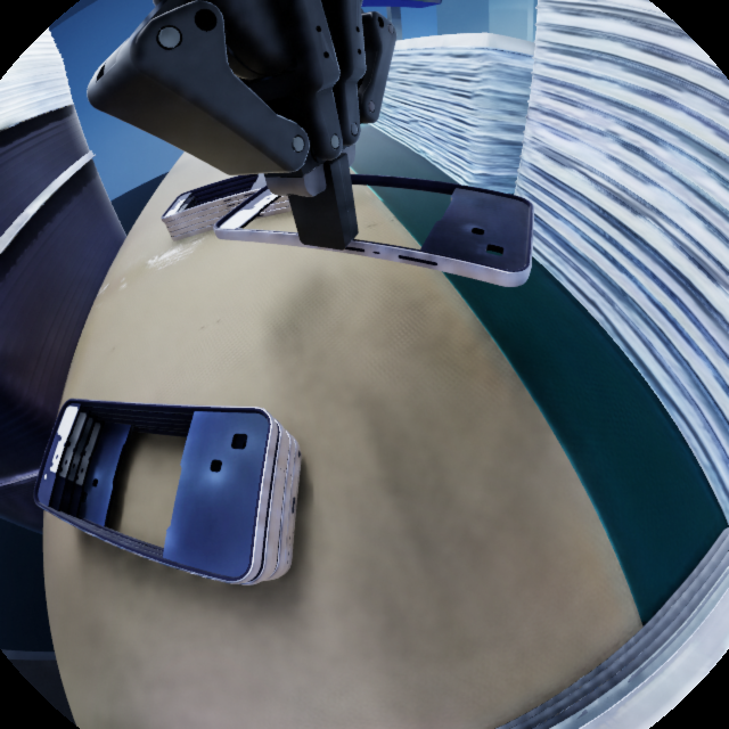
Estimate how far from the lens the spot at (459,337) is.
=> 0.20 metres
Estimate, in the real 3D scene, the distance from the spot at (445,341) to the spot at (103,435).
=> 0.24 metres
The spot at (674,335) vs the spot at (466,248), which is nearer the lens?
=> The spot at (466,248)
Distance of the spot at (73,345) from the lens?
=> 0.24 metres
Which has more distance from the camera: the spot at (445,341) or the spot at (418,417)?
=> The spot at (445,341)
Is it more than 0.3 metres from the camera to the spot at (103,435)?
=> No
